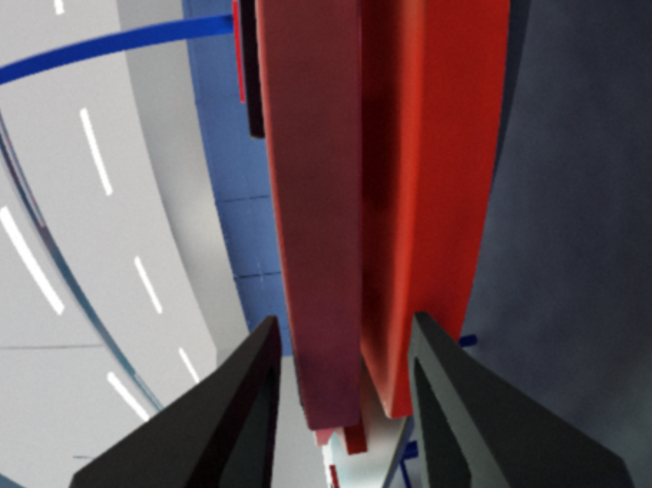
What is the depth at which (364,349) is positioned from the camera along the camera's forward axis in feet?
0.566

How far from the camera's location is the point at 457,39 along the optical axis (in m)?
0.067

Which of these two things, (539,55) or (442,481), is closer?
(442,481)

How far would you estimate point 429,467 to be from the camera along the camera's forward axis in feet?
0.285

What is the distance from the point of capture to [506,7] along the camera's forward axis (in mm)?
64

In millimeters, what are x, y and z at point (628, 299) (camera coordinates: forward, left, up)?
(838, -796, -155)

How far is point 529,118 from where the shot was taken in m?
1.196

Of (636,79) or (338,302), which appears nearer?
(338,302)

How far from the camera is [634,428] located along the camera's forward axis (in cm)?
79.3

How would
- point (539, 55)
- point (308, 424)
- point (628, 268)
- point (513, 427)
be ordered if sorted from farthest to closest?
1. point (539, 55)
2. point (628, 268)
3. point (308, 424)
4. point (513, 427)

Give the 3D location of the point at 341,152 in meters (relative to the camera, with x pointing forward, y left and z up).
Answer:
(0.084, -0.003, 0.020)

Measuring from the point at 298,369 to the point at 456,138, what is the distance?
8.3 cm

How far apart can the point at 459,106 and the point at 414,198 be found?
22 mm

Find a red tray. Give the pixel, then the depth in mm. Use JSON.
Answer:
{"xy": [301, 65], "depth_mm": 73}

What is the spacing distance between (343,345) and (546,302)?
1.364 metres

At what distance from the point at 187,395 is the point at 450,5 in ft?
0.296

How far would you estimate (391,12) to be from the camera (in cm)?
7.8

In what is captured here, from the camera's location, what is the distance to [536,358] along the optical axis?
4.309 feet
